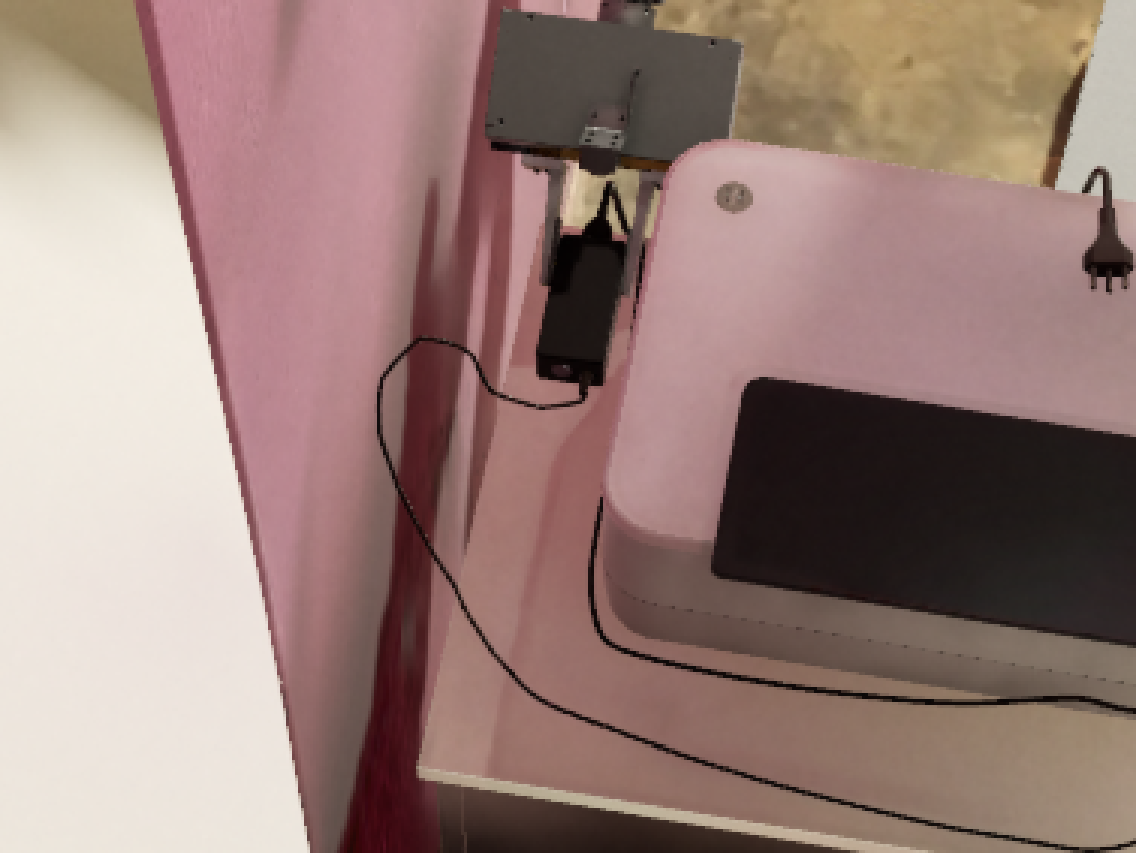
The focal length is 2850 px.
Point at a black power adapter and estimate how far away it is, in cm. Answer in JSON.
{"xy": [592, 281], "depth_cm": 183.6}
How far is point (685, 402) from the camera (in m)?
1.67
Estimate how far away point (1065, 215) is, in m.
1.74
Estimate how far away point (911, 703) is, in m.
1.73
